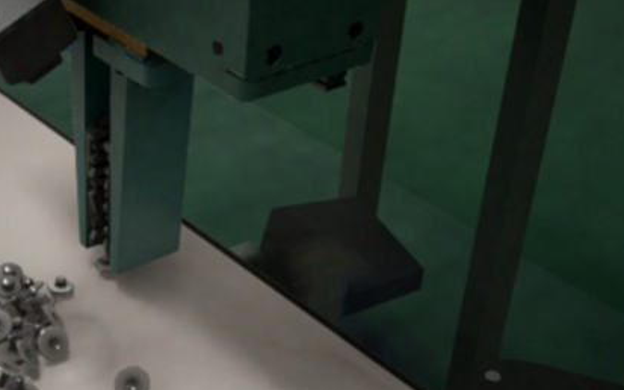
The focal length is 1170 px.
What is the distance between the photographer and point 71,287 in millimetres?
362

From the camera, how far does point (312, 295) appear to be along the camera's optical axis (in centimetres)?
132.3

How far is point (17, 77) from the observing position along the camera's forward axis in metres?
0.30

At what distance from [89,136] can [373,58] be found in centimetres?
114.1

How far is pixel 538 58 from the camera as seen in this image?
1257 mm

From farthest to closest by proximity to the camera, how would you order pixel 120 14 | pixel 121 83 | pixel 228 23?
pixel 121 83 → pixel 120 14 → pixel 228 23

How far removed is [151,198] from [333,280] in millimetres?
1004

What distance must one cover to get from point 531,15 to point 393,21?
0.25 m

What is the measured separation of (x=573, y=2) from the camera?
124.4 cm

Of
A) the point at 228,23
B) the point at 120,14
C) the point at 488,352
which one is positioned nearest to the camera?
the point at 228,23

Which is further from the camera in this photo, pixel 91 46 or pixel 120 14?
pixel 91 46

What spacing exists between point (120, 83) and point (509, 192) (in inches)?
41.28

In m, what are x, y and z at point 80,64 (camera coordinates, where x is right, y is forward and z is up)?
(-0.068, 0.341, 0.038)

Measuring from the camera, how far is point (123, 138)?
336 mm

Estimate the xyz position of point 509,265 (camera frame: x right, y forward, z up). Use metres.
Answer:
(0.233, 1.406, -0.083)

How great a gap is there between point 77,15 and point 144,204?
0.206ft

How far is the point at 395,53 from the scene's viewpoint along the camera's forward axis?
4.882ft

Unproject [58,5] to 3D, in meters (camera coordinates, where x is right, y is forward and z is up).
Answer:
(-0.066, 0.301, 0.049)

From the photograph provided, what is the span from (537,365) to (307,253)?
0.47 m

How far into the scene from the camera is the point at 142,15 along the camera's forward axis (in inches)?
11.52

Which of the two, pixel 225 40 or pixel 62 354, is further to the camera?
pixel 62 354

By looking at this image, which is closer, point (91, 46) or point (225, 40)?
point (225, 40)

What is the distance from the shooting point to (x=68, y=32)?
1.009 ft
